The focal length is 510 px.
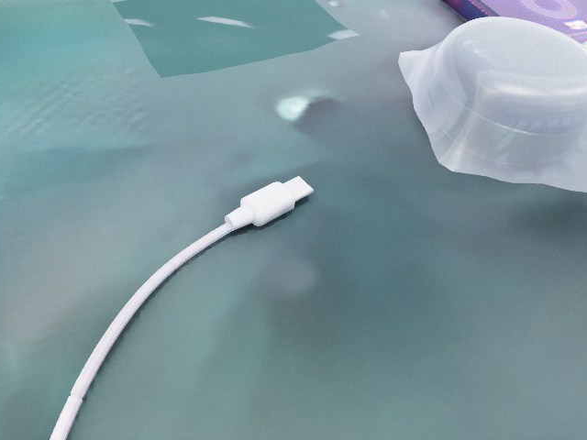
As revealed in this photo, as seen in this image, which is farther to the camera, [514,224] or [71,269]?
[514,224]

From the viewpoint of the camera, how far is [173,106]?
0.593 feet

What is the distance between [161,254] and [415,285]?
0.069 m

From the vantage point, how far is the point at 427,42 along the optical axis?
0.752 feet

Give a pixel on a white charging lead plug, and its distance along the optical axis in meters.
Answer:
(285,196), 0.148 meters

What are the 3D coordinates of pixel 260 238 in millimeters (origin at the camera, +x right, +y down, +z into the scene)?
(-9, 5, 146)

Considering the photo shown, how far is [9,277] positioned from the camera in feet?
0.427

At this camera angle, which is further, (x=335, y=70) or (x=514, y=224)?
(x=335, y=70)

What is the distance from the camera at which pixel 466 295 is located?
14.0 centimetres

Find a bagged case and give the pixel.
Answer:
[537, 129]

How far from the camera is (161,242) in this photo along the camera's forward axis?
14.2 cm

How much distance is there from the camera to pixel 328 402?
0.383 ft

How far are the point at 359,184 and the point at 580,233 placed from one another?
0.072 meters

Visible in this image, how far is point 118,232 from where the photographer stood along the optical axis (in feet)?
0.468

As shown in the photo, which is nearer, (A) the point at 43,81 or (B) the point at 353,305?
(B) the point at 353,305

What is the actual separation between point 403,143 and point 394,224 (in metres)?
0.039

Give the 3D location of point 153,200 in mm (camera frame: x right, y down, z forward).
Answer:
(-41, -6, 151)

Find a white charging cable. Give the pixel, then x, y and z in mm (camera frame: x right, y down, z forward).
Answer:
(90, 365), at (-44, 32, 113)

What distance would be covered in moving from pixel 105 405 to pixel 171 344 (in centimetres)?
1.9

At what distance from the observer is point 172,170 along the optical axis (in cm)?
16.0
